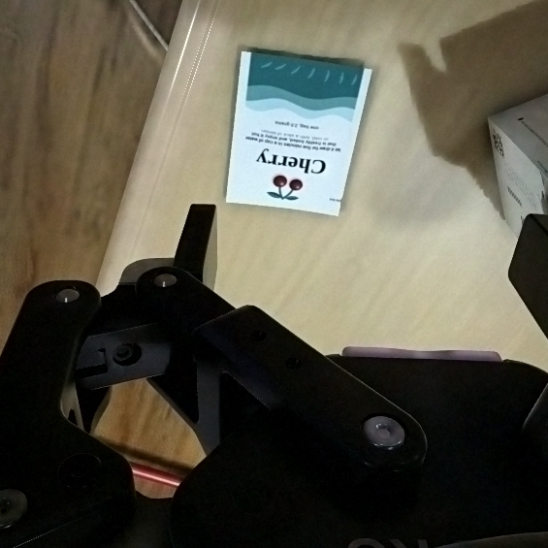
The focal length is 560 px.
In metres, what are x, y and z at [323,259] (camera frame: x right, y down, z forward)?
(0.031, -0.009, 0.348)

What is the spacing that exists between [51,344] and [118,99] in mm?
1026

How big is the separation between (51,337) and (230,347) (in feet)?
0.106

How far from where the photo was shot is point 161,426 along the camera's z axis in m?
1.525

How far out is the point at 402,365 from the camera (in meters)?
0.100

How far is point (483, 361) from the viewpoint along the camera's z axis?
0.335 feet

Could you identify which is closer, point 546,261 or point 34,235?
point 546,261

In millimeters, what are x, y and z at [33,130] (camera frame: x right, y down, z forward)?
(-458, -273, 1061)

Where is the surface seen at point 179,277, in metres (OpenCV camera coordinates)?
(-0.019, 0.001, 0.115)

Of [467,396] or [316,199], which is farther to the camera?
[316,199]

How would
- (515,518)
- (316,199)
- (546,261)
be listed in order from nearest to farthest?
(515,518) → (546,261) → (316,199)

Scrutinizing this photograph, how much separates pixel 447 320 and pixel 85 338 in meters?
0.313

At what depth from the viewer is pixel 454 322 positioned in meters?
0.378

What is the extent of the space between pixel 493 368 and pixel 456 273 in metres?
0.267

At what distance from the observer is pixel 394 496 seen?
7.6 cm

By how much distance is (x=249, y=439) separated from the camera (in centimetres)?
8.4

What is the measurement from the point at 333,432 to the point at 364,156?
25.3 centimetres

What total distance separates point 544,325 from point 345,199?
19.2 centimetres

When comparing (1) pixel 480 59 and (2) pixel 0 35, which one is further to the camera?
(2) pixel 0 35

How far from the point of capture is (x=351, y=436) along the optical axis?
0.248ft

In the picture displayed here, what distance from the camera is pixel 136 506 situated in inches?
3.07

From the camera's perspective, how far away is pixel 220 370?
95 mm

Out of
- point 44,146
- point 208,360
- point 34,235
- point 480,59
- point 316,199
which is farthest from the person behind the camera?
point 34,235
